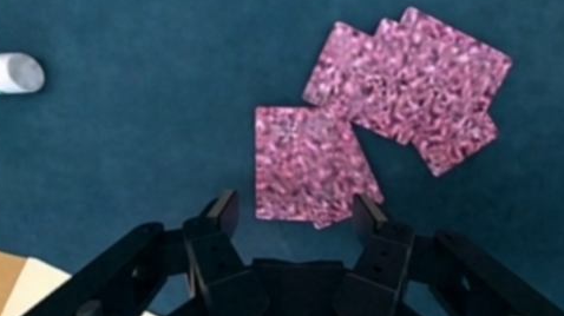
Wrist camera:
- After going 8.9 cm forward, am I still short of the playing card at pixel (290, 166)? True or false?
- False
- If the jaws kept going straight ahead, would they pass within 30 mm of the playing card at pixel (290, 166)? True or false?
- True
